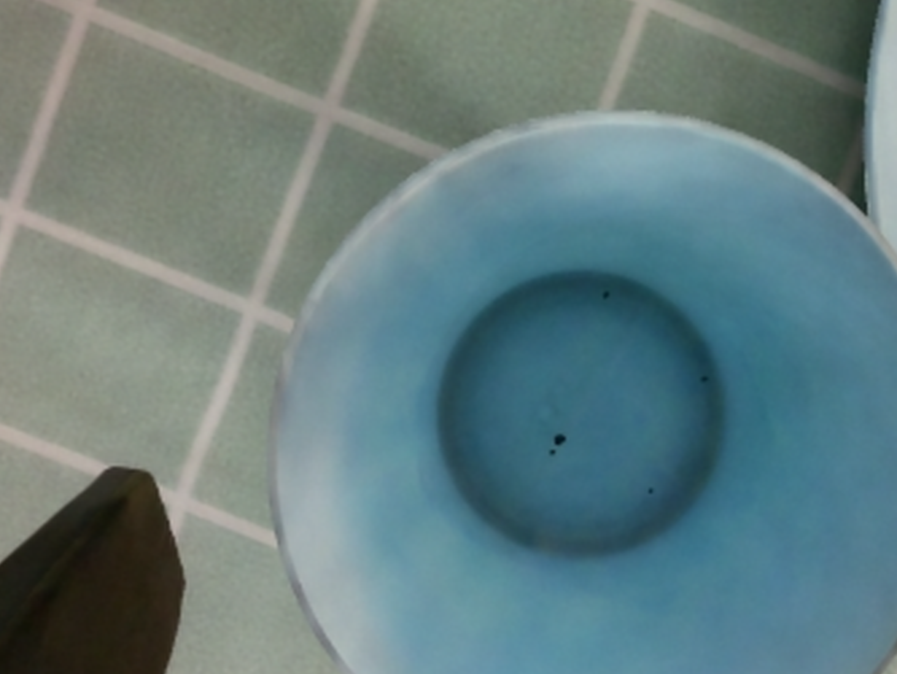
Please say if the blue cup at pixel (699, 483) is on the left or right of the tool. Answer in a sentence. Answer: Horizontally, the blue cup at pixel (699, 483) is offset from the gripper to the right.
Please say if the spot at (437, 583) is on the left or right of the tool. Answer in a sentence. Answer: Horizontally, the spot at (437, 583) is offset from the gripper to the left.
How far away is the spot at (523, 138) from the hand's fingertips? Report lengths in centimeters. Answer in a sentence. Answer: The spot at (523, 138) lies roughly 4.5 cm from the fingertips.
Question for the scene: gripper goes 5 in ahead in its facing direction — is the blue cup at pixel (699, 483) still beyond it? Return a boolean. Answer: False
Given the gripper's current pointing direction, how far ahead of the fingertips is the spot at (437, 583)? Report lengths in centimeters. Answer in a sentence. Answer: The approach depth from the fingertips to the spot at (437, 583) is about 1.2 cm.
